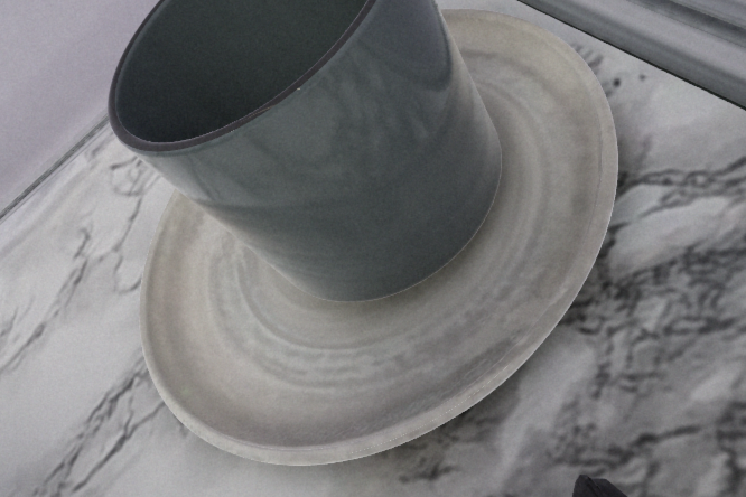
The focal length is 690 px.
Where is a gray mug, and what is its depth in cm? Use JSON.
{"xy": [366, 72], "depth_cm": 16.1}
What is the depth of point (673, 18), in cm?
28.6
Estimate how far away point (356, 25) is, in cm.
15.5
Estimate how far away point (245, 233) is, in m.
0.200
